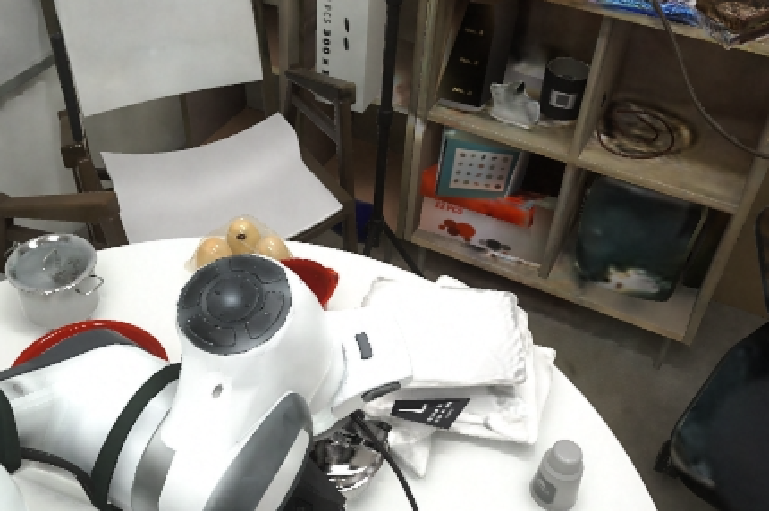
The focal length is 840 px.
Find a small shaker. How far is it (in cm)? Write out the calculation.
Location: (560, 497)
Endpoints: (538, 465), (579, 485)
Size in pixels = sqrt((579 - 538)^2 + (485 - 465)^2) = 46 px
True size: about 4.1 cm
Depth = focal length * true size / size in pixels = 840 * 4.1 / 46 = 74.9 cm
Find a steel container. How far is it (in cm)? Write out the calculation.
Location: (67, 311)
Endpoints: (23, 310), (100, 292)
Size in pixels = sqrt((100 - 23)^2 + (310 - 292)^2) = 79 px
True size: about 8.6 cm
Depth = focal length * true size / size in pixels = 840 * 8.6 / 79 = 91.4 cm
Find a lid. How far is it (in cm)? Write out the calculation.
Location: (47, 265)
Endpoints: (5, 263), (94, 263)
Size in pixels = 94 - 5 = 89 px
True size: about 9.9 cm
Depth = focal length * true size / size in pixels = 840 * 9.9 / 89 = 93.4 cm
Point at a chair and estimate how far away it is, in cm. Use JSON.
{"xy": [111, 15], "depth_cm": 171.6}
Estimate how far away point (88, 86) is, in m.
1.735
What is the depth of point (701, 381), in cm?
188.8
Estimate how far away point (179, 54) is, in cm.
180.0
